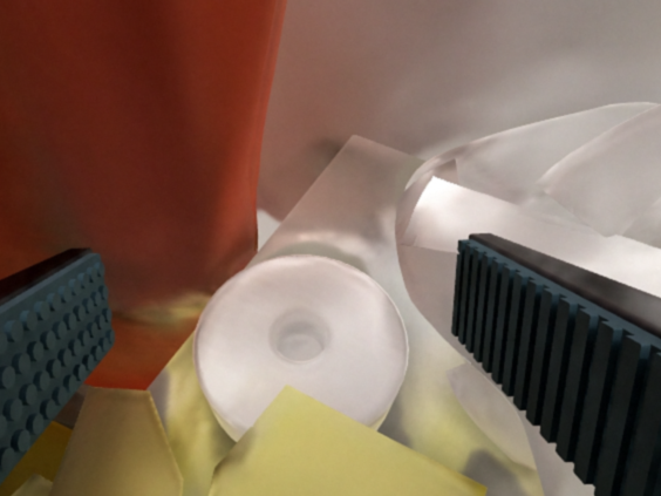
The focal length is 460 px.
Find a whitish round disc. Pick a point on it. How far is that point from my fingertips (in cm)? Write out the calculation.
Where the fingertips would meet: pixel (283, 280), depth ≈ 11.3 cm
Whitish round disc: pixel (265, 320), depth ≈ 13.3 cm
Forward = object depth - fingertip depth = 13.3 - 11.3 = 2.0 cm
Right of the fingertips ≈ -0.6 cm
Down from the fingertips ≈ 1.1 cm
Total distance = sqrt(forward^2 + right^2 + down^2) = sqrt(2.0^2 + (-0.6)^2 + 1.1^2) = 2.4 cm
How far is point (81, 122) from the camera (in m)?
0.107
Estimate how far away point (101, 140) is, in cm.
11.2
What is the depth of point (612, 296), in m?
0.061
